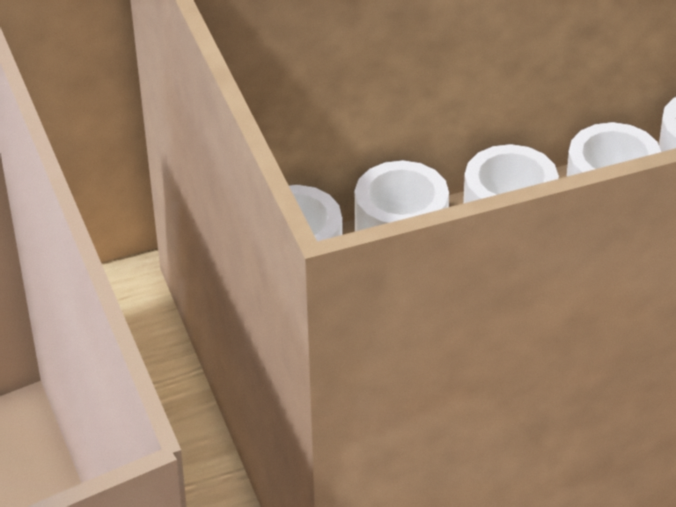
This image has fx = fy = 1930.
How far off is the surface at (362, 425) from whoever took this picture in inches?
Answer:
13.0 in
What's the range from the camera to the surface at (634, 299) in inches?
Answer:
13.1 in
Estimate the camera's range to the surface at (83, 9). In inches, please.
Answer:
15.6 in
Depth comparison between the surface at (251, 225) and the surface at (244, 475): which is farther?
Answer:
the surface at (244, 475)
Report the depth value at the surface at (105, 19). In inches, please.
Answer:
15.8 in
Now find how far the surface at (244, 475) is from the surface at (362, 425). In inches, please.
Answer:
3.1 in
